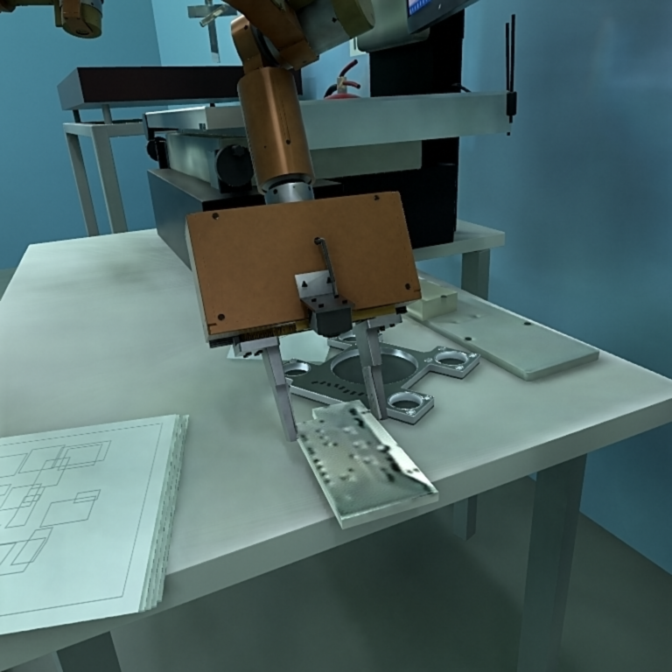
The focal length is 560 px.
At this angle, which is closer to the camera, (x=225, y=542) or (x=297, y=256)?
(x=225, y=542)

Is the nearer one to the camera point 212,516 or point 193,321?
point 212,516

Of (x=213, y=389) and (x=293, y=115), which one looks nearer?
(x=293, y=115)

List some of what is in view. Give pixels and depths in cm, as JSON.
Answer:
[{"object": "black knob", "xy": [235, 171], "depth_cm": 69.9}, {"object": "small shiny metal plate", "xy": [377, 472], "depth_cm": 34.6}, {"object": "grey long metal plate", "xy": [524, 344], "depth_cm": 54.9}]

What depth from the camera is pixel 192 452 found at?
0.421 metres

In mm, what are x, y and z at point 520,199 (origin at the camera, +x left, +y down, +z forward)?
(-429, -319, 1299)

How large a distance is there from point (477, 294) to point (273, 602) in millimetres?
747

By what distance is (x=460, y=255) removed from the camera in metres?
1.535

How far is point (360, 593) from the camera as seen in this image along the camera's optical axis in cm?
115.8

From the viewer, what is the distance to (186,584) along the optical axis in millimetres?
318

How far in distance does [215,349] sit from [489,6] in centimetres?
110.4

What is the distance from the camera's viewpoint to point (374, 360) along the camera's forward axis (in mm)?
401

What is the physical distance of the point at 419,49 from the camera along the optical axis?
97.6 cm

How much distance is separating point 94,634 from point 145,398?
0.232m

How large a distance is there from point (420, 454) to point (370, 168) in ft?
1.888

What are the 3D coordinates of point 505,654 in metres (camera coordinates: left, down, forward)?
(-0.308, 0.578, 1.015)

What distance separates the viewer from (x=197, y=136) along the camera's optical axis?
873 millimetres

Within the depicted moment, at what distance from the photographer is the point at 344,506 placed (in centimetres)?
31.8
